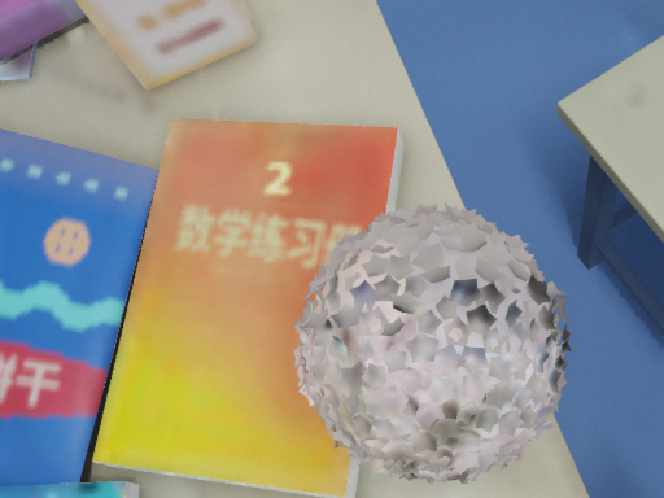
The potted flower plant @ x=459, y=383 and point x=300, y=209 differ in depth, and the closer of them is the potted flower plant @ x=459, y=383.
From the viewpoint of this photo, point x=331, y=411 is 39.9 cm away.
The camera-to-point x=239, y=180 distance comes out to 57.5 cm.
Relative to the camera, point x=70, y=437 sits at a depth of 54.5 cm.
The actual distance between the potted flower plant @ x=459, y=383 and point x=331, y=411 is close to 6.2 cm.
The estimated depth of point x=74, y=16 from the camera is 66.0 cm.
